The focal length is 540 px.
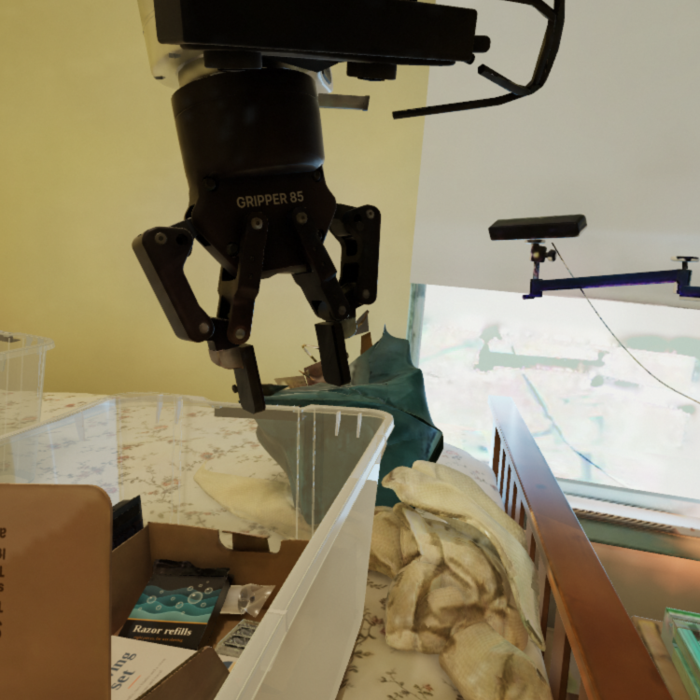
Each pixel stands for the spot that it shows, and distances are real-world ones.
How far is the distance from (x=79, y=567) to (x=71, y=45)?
1.987 meters

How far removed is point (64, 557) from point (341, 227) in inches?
8.47

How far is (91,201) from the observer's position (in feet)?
5.856

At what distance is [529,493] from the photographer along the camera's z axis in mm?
806

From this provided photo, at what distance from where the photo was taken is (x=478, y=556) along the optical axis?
0.672m

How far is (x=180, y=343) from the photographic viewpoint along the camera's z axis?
1.784 metres

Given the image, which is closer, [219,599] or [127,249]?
[219,599]

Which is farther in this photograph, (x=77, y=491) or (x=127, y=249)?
(x=127, y=249)

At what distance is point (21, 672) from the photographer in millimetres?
247

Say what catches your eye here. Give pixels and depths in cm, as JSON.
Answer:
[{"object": "small clear plastic packet", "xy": [244, 598], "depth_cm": 68.9}, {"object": "cream blanket", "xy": [437, 589], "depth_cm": 67.9}]

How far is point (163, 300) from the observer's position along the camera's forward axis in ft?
0.888

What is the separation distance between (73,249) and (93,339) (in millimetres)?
309

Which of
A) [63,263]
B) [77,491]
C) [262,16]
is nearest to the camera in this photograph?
[262,16]

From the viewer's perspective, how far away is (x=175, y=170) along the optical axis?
169.5cm

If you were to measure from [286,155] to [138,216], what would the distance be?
1.666 meters

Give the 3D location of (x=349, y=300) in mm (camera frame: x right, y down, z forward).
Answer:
(0, -30, 318)

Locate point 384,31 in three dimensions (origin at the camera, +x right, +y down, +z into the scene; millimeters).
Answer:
(14, -129, 212)

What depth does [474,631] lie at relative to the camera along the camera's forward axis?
61.1 cm
